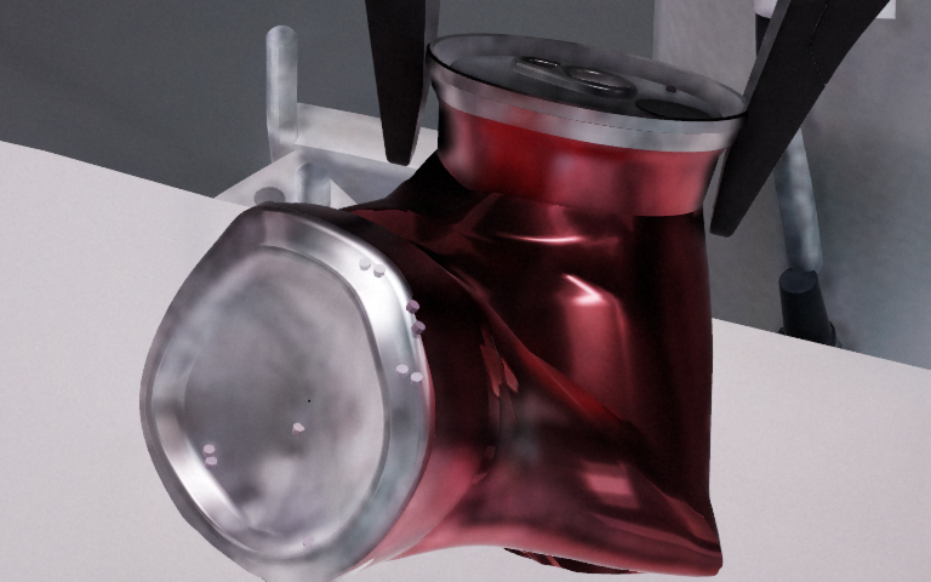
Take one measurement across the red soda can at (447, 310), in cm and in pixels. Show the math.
Physical span ≈ 9.0 cm
Opposite edges: (174, 295), (712, 326)
Apparent span = √((712 − 174)² + (326 − 295)²) = 539 px
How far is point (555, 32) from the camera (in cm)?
204.0
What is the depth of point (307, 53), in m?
2.027
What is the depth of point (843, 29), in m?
0.606
